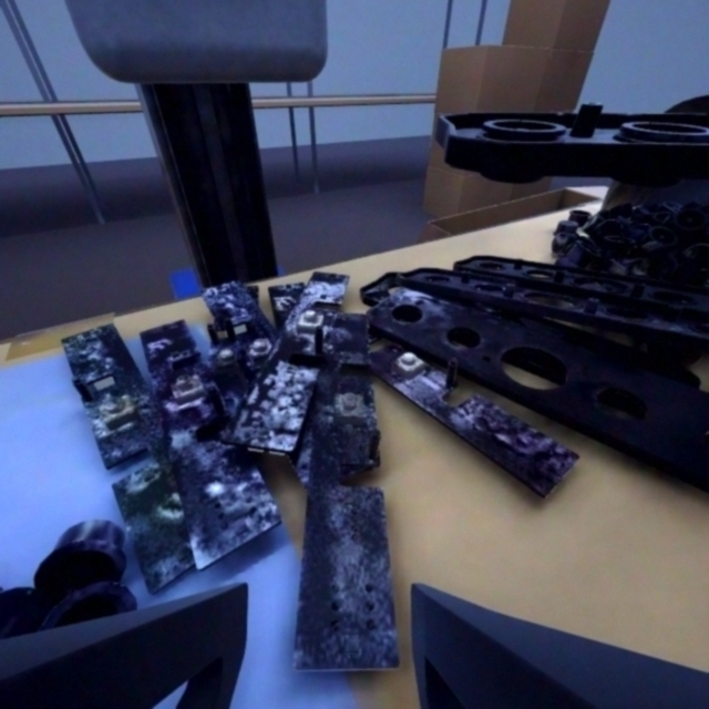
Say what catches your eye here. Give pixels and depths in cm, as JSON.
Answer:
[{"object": "long dark circuit board", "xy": [337, 604], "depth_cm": 8.8}, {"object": "black plate", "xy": [593, 373], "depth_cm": 15.8}]

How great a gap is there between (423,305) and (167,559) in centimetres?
17.0

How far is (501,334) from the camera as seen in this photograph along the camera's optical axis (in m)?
0.183

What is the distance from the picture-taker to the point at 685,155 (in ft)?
0.218

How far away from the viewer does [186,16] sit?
0.213 meters

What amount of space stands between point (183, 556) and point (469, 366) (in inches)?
5.36

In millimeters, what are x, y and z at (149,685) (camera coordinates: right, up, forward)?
(-25, -41, 42)

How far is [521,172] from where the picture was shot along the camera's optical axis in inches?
2.80

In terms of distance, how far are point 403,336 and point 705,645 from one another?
0.145 m

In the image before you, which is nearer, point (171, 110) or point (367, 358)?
point (367, 358)

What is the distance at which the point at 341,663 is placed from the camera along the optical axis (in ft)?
0.263

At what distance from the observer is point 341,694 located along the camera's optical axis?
85mm

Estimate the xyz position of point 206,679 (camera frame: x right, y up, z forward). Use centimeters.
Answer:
(-2.7, -5.9, 6.2)

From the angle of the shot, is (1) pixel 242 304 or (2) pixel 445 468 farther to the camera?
(1) pixel 242 304

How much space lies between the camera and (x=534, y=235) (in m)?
0.336

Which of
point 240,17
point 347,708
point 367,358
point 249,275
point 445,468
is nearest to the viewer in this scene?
point 347,708

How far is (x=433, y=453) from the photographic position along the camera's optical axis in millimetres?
140

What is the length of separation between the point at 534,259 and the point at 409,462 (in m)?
0.237
